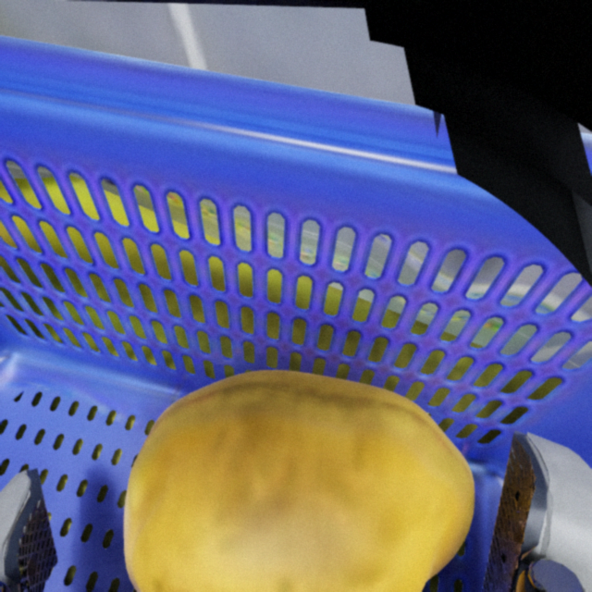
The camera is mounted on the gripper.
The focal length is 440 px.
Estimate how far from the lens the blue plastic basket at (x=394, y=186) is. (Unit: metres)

0.073 m

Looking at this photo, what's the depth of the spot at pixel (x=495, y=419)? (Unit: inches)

5.0 in

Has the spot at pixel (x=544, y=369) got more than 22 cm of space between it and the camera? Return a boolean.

false

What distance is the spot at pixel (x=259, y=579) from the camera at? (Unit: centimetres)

8.3 cm

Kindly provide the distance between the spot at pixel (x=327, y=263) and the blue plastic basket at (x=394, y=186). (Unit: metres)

0.024 m

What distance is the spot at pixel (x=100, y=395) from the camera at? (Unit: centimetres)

15.9 cm

